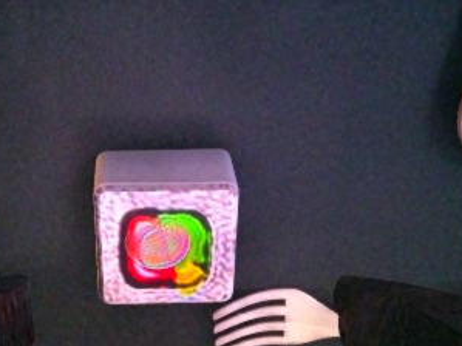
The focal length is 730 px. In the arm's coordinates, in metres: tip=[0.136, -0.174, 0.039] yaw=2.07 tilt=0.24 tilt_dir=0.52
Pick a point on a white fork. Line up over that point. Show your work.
White fork: pixel (309, 323)
Where the gripper would land: (174, 210)
Error right in the image ≈ 0.046 m
Error up in the image ≈ -0.053 m
Image right, in the arm's axes = (cos(yaw), sin(yaw)) = (cos(2.07), sin(2.07)) = (-0.479, 0.878)
Image up, in the arm's axes = (-sin(yaw), cos(yaw)) = (-0.878, -0.479)
Move = error right * image right + error up * image up = 0.046 * (-0.479, 0.878) + (-0.053) * (-0.878, -0.479) = (0.025, 0.066) m
New position = tip + move = (0.136, -0.174) + (0.025, 0.066) = (0.161, -0.108) m
Length of the move = sqrt(0.025^2 + 0.066^2) = 0.071 m
Lined up before moving (within 0.02 m)? 0.071 >= 0.02, so no
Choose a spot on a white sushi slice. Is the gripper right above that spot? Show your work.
White sushi slice: pixel (164, 255)
Where the gripper would land: (174, 210)
Error right in the image ≈ -0.002 m
Error up in the image ≈ -0.014 m
Image right, in the arm's axes = (cos(yaw), sin(yaw)) = (cos(2.07), sin(2.07)) = (-0.479, 0.878)
Image up, in the arm's axes = (-sin(yaw), cos(yaw)) = (-0.878, -0.479)
Move = error right * image right + error up * image up = -0.002 * (-0.479, 0.878) + (-0.014) * (-0.878, -0.479) = (0.013, 0.005) m
New position = tip + move = (0.136, -0.174) + (0.013, 0.005) = (0.149, -0.169) m
Length of the move = sqrt(0.013^2 + 0.005^2) = 0.014 m
Lined up (within 0.02 m)? 0.014 < 0.02, so yes
